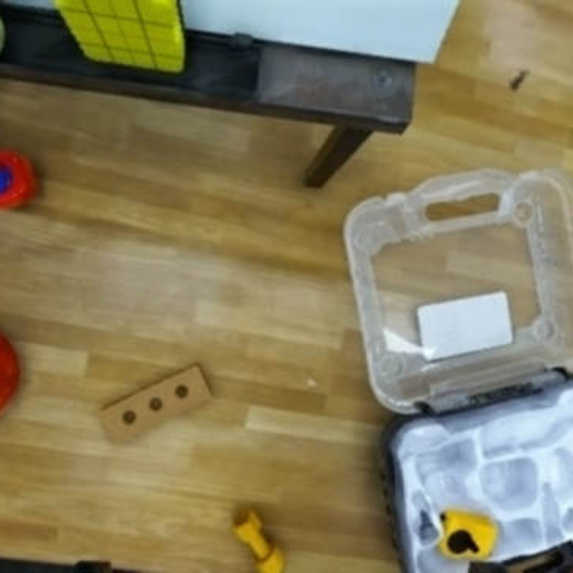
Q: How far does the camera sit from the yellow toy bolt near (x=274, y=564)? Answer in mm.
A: Roughly 386 mm.
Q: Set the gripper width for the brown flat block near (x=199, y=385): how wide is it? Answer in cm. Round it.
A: Something like 4 cm.
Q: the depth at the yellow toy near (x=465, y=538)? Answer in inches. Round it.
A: The camera is 16 in from the yellow toy near (x=465, y=538).
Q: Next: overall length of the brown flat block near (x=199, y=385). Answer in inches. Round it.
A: That's around 5 in.
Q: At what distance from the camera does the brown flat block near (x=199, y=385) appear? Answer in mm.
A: It's about 391 mm away.
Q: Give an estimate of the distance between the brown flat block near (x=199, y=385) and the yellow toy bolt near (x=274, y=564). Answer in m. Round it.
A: 0.21 m or so.
